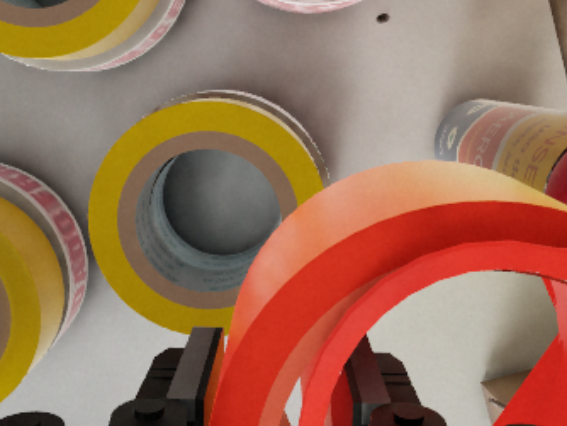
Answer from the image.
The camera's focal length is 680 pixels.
Q1. Determine the displacement, expressed in the gripper frame, that brings the fingertips to the red-lettered tape roll located at x=9, y=182. (Unit: inches)
A1. left by 6.4in / up by 0.0in / forward by 10.4in

